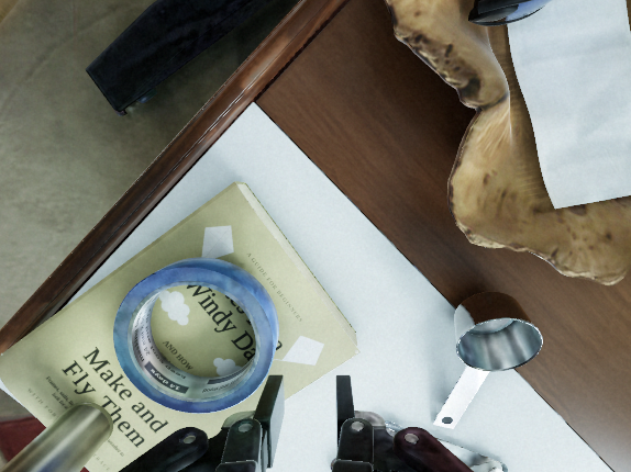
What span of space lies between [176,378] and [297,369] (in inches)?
3.06

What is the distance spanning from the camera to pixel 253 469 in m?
0.10

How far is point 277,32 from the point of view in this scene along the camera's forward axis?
0.747 ft

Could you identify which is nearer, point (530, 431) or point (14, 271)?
point (530, 431)

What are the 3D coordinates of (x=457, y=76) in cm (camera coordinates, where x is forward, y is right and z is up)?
(19.3, 7.9, 8.8)

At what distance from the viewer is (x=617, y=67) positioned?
21.8 cm

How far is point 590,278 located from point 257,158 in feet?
0.74

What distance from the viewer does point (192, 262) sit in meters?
0.21

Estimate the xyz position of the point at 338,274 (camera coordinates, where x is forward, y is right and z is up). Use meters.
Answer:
(0.259, 0.017, -0.030)

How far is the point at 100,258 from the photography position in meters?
0.26

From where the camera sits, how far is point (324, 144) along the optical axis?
24.8 cm

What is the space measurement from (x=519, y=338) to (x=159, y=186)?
0.27m

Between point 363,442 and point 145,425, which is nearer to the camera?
point 363,442

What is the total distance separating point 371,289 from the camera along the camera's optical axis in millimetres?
259

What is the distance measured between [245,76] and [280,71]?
3.0cm

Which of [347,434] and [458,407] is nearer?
[347,434]

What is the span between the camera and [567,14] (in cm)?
22.2
